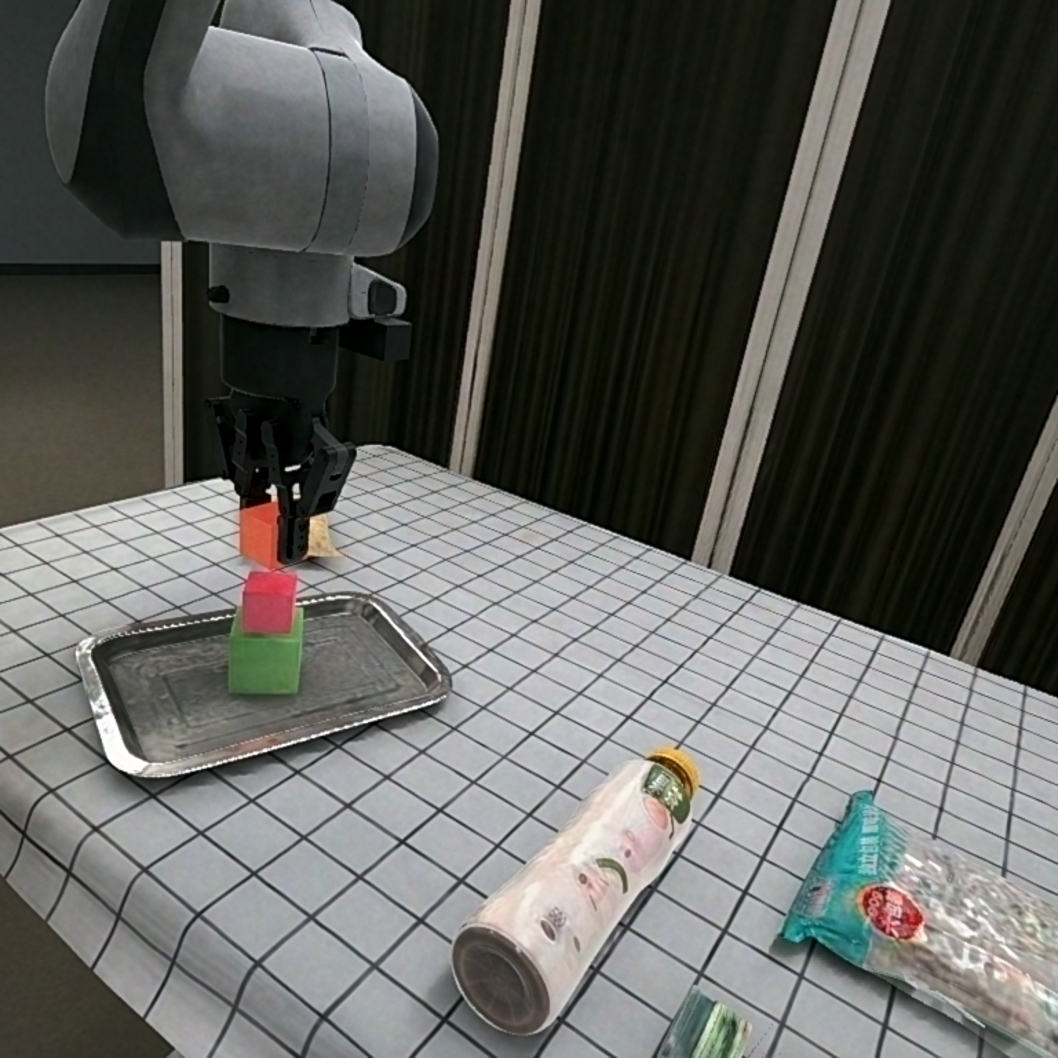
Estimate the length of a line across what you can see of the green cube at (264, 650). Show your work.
Actual span ~ 5.2 cm
Opposite edges: (228, 648), (301, 652)
Apparent span = sqrt((301 - 228)**2 + (652 - 648)**2) = 73 px
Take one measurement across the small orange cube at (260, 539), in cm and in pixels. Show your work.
Actual span ~ 4.4 cm
Opposite edges: (256, 505), (263, 565)
Apparent span = sqrt((263 - 256)**2 + (565 - 505)**2) = 60 px
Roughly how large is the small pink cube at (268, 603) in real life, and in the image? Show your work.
Actual span ~ 4.7 cm
Opposite edges: (267, 633), (270, 572)
Apparent span = sqrt((270 - 267)**2 + (633 - 572)**2) = 61 px
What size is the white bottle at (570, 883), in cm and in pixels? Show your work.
Actual span ~ 18.8 cm
Opposite edges: (478, 1013), (661, 757)
Apparent span = sqrt((661 - 478)**2 + (1013 - 757)**2) = 315 px
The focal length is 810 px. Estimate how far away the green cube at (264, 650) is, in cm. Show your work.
Distance = focal length * actual span / apparent span = 810 * 5.2 / 73 = 57.7 cm
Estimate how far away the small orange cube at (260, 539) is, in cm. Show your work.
Distance = focal length * actual span / apparent span = 810 * 4.4 / 60 = 59.4 cm
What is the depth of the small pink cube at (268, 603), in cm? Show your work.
Distance = focal length * actual span / apparent span = 810 * 4.7 / 61 = 62.4 cm
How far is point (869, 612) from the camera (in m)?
1.414
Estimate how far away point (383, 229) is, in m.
0.421
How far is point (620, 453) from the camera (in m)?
1.409
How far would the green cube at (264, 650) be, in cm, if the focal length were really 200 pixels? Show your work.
Distance = focal length * actual span / apparent span = 200 * 5.2 / 73 = 14.2 cm
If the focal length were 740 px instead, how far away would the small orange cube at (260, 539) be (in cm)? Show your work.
Distance = focal length * actual span / apparent span = 740 * 4.4 / 60 = 54.3 cm
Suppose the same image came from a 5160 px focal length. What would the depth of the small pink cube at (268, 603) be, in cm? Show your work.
Distance = focal length * actual span / apparent span = 5160 * 4.7 / 61 = 397.6 cm
